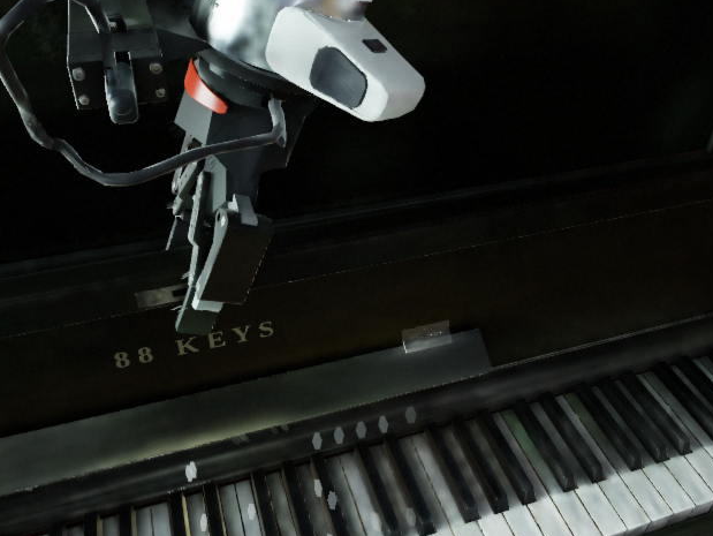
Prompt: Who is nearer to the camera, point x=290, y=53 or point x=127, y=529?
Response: point x=290, y=53

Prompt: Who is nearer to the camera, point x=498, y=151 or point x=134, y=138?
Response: point x=134, y=138

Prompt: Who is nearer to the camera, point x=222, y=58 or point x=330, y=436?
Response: point x=222, y=58

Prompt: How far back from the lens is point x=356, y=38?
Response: about 13.7 inches

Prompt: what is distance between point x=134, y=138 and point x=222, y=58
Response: about 8.1 inches

